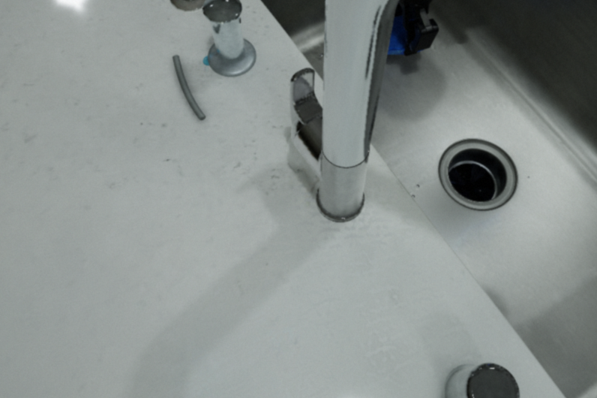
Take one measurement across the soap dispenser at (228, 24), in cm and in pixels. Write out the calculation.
Actual size: about 3.1 cm
Edges: (211, 31), (240, 20)
Size in pixels = sqrt((240 - 211)^2 + (31 - 20)^2) = 31 px
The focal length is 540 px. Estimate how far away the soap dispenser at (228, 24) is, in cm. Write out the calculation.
Depth = focal length * actual size / size in pixels = 540 * 3.1 / 31 = 54.0 cm
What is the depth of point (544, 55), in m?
0.851
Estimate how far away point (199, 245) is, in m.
0.508
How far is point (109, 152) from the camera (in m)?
0.545
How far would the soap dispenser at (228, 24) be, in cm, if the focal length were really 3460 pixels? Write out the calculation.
Depth = focal length * actual size / size in pixels = 3460 * 3.1 / 31 = 346.0 cm
